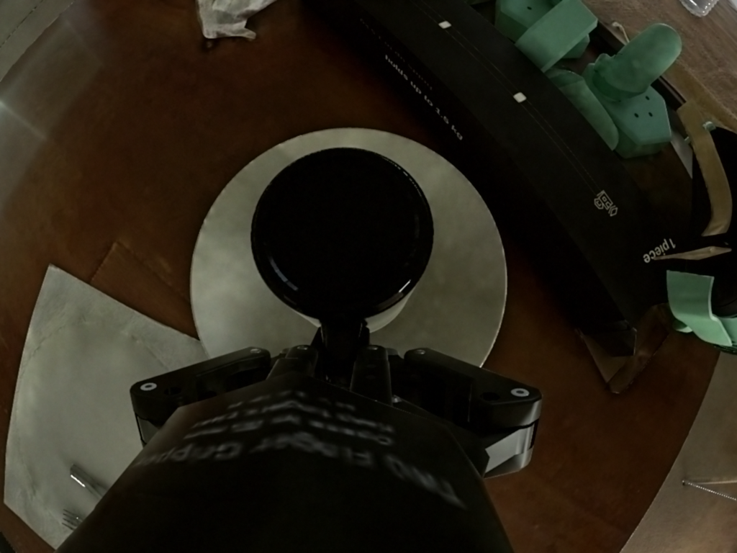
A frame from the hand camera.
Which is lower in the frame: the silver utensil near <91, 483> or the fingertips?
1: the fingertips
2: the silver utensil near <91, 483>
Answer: 2: the silver utensil near <91, 483>
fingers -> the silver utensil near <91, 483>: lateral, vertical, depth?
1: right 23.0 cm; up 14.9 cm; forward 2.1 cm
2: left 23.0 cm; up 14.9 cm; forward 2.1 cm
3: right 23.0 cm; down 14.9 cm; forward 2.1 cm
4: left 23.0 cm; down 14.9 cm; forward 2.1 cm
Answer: 4: left 23.0 cm; down 14.9 cm; forward 2.1 cm
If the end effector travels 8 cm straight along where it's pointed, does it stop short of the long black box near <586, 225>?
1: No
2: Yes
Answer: 1: No
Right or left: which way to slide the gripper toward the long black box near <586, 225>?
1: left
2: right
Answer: 2: right
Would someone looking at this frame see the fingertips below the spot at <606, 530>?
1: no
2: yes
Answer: 1: no
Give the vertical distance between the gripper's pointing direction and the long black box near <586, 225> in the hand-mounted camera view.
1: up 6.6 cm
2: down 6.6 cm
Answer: 1: up 6.6 cm
